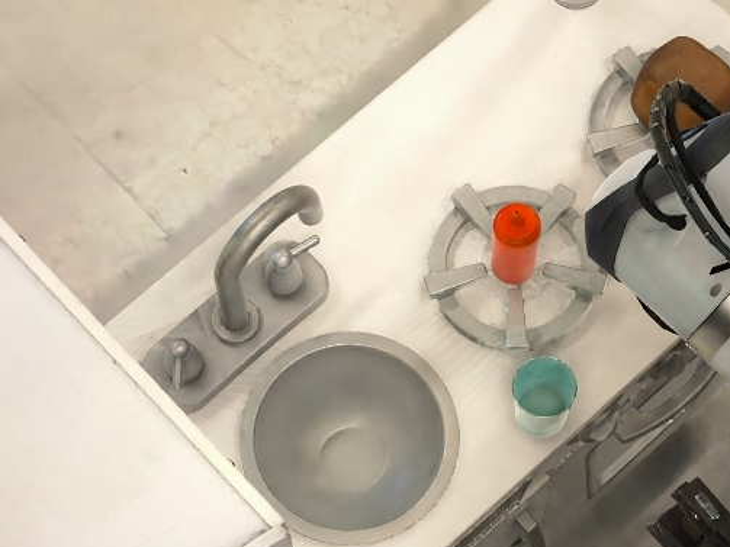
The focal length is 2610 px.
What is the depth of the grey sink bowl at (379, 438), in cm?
200.3
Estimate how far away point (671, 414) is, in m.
2.078
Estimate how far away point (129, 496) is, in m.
1.541
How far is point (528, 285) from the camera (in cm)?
197.9
